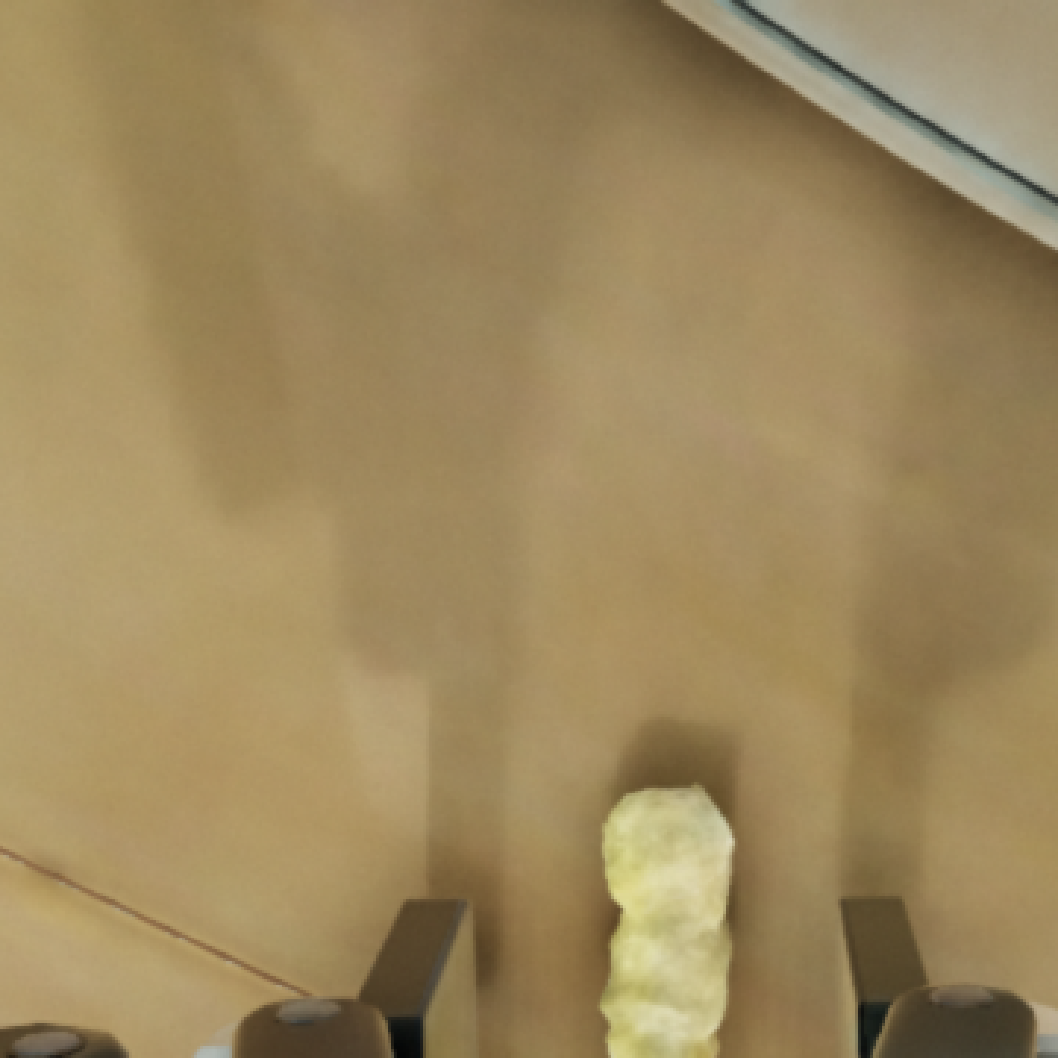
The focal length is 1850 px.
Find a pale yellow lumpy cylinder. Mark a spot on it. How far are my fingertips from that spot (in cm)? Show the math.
Where the fingertips would meet: pixel (660, 993), depth ≈ 19.2 cm
Pale yellow lumpy cylinder: pixel (674, 938), depth ≈ 18.9 cm
Forward = object depth - fingertip depth = 18.9 - 19.2 = -0.3 cm
Right of the fingertips ≈ 0.2 cm
Down from the fingertips ≈ -0.6 cm
Total distance = sqrt(forward^2 + right^2 + down^2) = sqrt((-0.3)^2 + 0.2^2 + (-0.6)^2) = 0.7 cm
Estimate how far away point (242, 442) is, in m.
0.19
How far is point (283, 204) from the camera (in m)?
0.19
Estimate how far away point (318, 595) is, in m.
0.19
